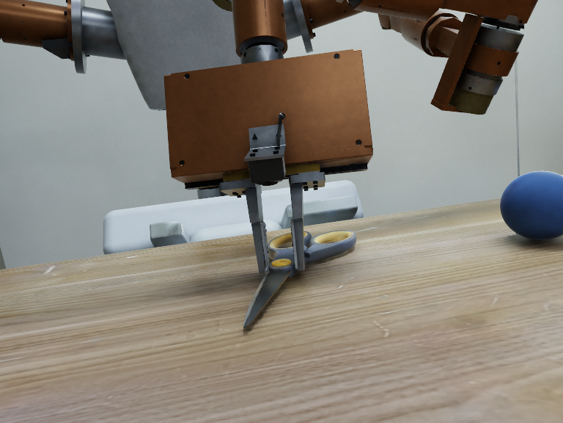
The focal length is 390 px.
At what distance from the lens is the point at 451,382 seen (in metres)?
0.164

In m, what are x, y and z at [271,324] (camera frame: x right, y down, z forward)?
(-0.006, 0.068, 0.236)

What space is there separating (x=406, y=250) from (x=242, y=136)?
0.176 metres

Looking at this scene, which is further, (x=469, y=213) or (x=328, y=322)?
(x=469, y=213)

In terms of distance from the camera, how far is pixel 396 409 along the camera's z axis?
0.152 m

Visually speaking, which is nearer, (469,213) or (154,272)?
(154,272)

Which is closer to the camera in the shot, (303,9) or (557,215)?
(557,215)

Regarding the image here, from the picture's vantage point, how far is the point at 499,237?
1.165 feet

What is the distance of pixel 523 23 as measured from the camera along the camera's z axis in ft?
1.538

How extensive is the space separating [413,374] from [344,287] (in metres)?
0.112

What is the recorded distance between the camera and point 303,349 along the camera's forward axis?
204 mm

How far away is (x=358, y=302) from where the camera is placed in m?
0.254

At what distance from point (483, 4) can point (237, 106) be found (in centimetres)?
34.3

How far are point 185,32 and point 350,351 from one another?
2.419 feet

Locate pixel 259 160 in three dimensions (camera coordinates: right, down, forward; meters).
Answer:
(-0.015, -0.035, 0.267)

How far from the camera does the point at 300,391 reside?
170 mm

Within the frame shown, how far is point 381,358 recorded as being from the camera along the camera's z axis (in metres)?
0.188
